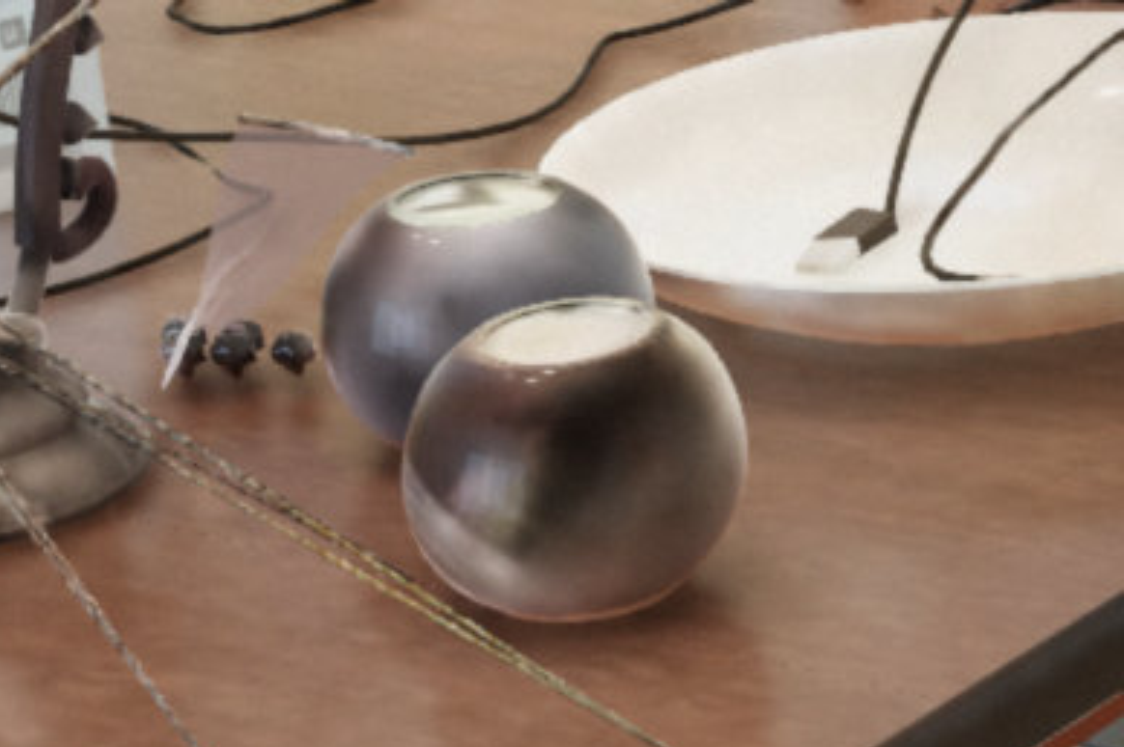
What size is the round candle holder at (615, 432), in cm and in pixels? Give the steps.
Physical size: about 7.4 cm
Edge pixels: (403, 460), (746, 460)
Apparent size = 746 - 403 = 343 px
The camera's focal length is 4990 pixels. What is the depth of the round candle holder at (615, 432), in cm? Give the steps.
Depth = focal length * physical size / apparent size = 4990 * 7.4 / 343 = 107.7 cm
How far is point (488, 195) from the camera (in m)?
1.182
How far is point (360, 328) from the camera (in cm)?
116.3
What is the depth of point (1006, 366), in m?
1.199
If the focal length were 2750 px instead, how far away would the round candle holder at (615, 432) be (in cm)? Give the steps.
Depth = focal length * physical size / apparent size = 2750 * 7.4 / 343 = 59.3 cm
